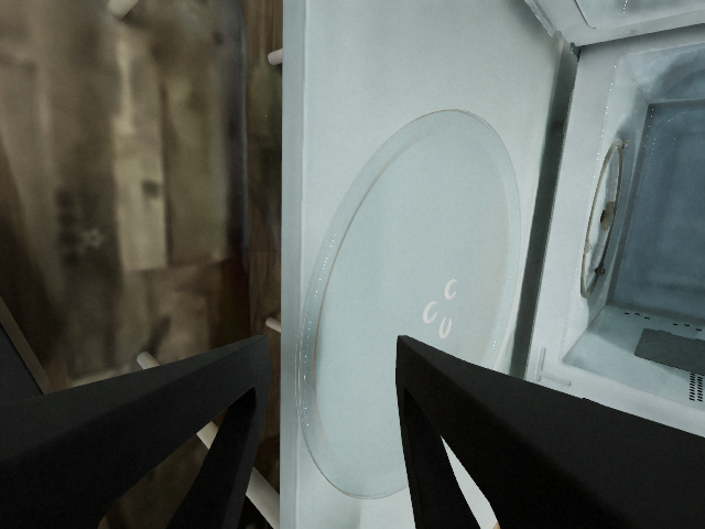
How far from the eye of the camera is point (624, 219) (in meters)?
0.496

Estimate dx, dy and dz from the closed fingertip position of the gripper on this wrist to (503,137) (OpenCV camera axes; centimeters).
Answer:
(12.4, -12.5, 18.1)

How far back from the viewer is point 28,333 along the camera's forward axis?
2.202 feet

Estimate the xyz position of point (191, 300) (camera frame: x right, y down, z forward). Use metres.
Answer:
(-0.409, 0.091, 0.889)

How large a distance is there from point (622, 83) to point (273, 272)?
2.957ft

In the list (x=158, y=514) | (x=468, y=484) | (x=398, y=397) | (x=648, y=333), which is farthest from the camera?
(x=158, y=514)

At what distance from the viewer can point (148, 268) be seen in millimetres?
802

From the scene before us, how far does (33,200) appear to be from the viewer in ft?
2.104

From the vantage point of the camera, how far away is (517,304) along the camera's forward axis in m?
0.381

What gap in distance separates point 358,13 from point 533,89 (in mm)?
220

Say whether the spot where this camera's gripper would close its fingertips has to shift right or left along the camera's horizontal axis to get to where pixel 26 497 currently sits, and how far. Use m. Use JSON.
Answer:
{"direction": "left", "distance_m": 0.020}

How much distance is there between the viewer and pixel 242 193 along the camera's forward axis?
935mm

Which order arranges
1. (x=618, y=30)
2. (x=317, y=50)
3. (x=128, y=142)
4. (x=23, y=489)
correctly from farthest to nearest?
(x=128, y=142) > (x=618, y=30) > (x=317, y=50) > (x=23, y=489)

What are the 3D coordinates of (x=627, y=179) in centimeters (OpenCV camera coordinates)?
(36.8, -11.4, 46.9)

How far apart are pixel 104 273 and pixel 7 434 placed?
868mm

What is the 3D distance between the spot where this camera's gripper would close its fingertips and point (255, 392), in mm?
23

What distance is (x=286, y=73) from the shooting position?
14.4 cm

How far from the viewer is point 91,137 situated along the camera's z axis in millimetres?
685

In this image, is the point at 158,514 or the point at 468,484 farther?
the point at 158,514

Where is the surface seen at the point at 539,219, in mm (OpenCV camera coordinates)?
(202, -48, 380)

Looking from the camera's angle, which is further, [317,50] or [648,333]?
[648,333]

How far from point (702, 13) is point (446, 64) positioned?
0.610ft

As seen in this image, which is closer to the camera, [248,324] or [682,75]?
[682,75]

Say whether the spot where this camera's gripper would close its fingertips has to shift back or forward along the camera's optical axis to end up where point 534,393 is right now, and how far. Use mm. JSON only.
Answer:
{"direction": "back", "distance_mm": 53}

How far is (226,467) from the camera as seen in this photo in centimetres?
7.0

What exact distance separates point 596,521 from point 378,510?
0.892ft

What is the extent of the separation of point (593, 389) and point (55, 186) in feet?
2.933
